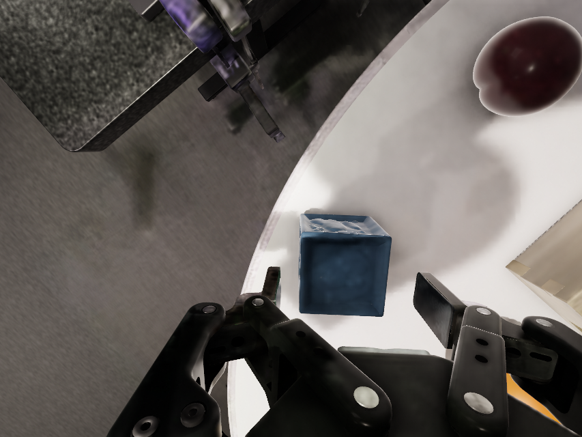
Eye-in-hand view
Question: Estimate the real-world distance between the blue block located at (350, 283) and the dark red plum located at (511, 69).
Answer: 148 mm.

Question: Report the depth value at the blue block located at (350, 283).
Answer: 175 mm.

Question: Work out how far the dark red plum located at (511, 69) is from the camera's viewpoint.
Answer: 151 mm.

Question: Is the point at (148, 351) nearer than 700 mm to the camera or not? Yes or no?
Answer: No.

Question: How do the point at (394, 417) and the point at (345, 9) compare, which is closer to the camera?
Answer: The point at (394, 417).

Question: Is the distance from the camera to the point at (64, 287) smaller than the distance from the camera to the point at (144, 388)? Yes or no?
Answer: No.

